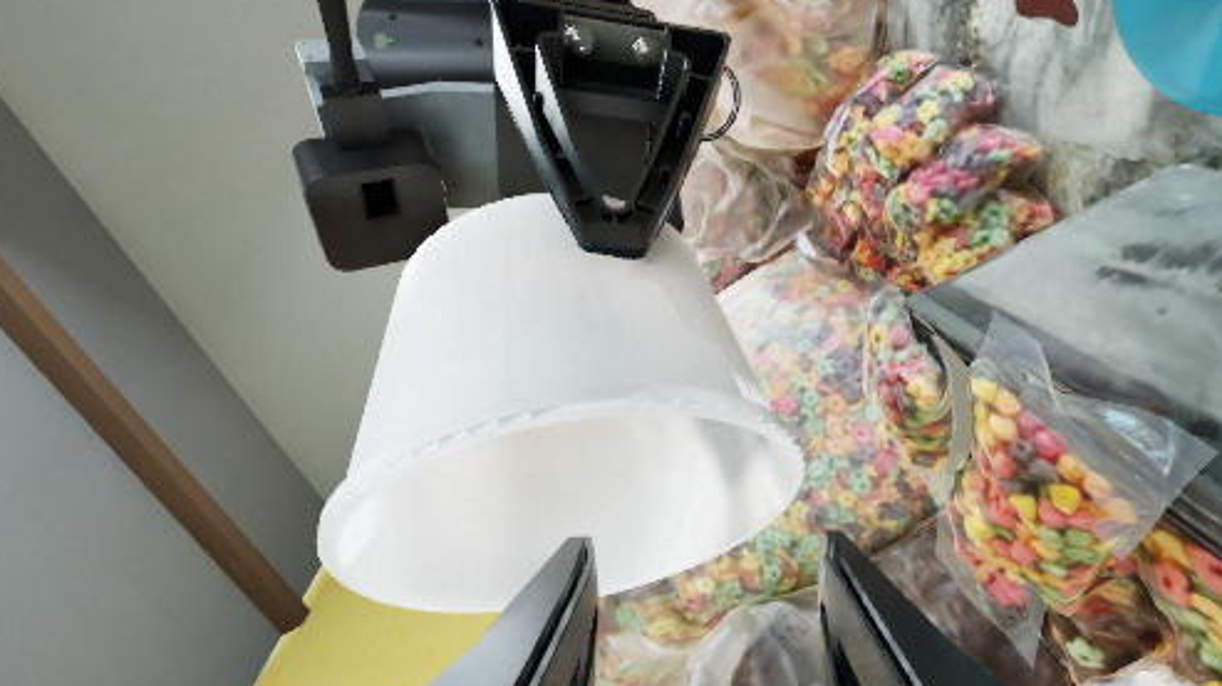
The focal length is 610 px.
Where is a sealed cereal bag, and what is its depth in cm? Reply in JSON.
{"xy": [905, 382], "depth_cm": 32.5}
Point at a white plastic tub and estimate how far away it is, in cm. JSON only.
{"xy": [479, 447], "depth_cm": 19.1}
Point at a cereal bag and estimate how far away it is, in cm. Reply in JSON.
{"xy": [967, 157], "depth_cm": 49.2}
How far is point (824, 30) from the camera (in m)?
0.544
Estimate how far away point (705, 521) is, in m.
0.183
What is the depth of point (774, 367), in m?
0.634
